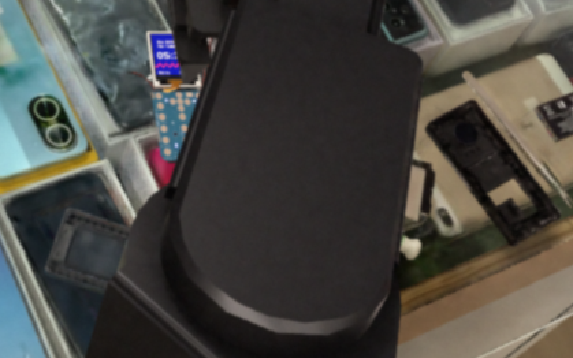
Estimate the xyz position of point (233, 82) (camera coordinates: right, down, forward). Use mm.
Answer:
(-20, -36, 465)

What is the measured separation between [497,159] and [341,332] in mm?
557

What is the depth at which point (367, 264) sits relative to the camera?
1.381 feet

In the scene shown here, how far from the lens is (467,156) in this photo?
93.4 cm

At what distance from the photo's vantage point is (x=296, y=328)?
1.295 feet

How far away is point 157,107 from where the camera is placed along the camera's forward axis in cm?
87.8

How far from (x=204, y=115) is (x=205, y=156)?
0.02 meters

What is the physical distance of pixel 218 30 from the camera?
2.398 ft

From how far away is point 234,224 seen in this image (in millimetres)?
415

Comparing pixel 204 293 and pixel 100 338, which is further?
pixel 100 338

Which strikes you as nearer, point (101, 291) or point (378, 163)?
point (378, 163)

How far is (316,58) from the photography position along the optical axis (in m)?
0.49

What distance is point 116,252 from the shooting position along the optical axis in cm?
81.9

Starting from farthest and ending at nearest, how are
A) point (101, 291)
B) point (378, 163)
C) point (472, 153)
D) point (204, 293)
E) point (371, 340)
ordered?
point (472, 153) → point (101, 291) → point (378, 163) → point (371, 340) → point (204, 293)

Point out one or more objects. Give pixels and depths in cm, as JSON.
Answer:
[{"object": "black phone battery", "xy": [555, 112], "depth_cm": 97.5}]

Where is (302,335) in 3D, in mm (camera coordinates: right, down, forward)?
(5, 50, 396)

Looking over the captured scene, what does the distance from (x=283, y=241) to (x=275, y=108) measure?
0.07 metres

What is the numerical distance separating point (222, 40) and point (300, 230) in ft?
0.34
